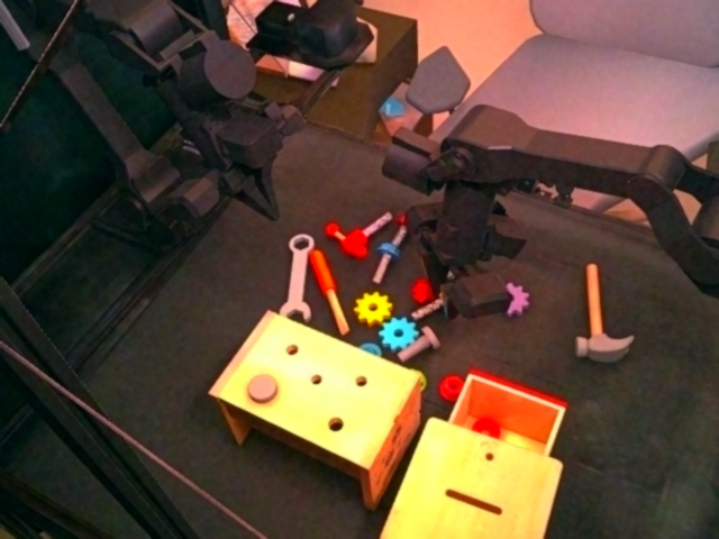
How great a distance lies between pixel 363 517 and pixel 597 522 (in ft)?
0.88

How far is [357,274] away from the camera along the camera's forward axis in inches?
42.40

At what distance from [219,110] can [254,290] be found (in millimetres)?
350

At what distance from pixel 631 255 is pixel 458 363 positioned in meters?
0.31

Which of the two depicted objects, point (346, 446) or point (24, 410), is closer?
point (346, 446)

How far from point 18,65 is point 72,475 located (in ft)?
1.93

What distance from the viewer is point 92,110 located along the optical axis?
96.1 centimetres

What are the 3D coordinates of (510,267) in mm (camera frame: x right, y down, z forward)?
(221, -2, 1062)

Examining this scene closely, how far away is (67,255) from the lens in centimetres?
114.8

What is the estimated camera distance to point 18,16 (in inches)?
33.67

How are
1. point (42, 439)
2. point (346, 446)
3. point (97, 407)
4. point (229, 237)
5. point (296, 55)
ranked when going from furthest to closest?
point (296, 55), point (229, 237), point (42, 439), point (346, 446), point (97, 407)

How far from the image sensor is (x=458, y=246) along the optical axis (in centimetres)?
83.5

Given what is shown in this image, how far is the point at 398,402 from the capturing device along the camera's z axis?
0.80 m

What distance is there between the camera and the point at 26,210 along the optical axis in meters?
1.16

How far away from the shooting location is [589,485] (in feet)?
2.80

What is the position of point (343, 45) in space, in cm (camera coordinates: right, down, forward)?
(-3.1, -42.2, 137.1)

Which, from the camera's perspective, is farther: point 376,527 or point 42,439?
point 42,439
